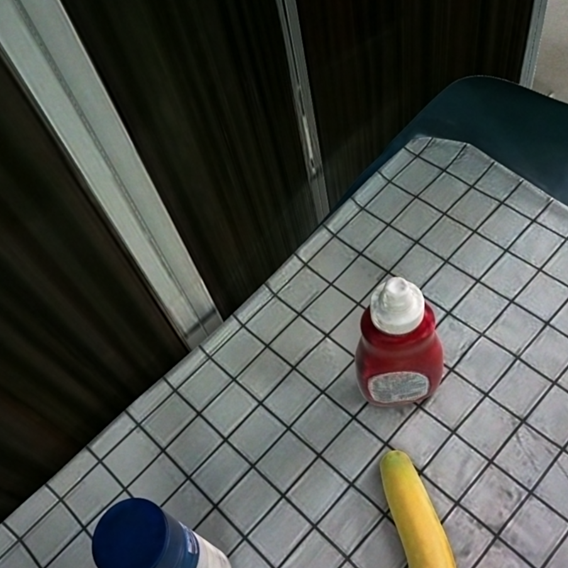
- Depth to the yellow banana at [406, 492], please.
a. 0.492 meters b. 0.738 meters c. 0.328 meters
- a.
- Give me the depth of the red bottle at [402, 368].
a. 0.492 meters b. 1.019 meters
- a.
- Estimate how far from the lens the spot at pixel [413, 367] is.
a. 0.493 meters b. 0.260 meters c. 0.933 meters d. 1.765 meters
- a.
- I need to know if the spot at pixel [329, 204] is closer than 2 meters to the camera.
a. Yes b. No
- a.
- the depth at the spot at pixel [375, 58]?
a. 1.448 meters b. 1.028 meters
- b.
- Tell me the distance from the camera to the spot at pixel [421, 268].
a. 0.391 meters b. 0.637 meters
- b.
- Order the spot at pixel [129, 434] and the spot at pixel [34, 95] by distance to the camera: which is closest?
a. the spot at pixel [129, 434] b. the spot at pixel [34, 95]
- b.
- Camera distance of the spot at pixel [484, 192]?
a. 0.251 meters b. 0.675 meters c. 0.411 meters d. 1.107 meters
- b.
